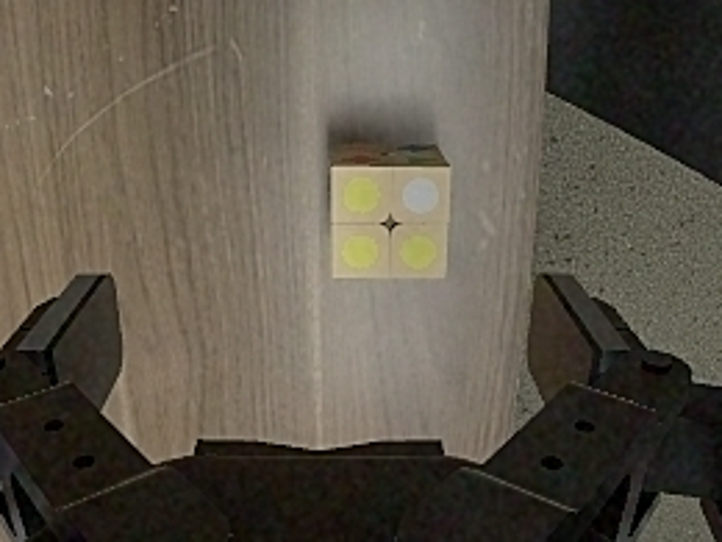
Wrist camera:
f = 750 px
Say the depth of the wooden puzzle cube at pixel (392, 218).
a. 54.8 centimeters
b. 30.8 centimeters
b
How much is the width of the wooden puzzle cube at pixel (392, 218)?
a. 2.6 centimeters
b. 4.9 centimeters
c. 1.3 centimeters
b
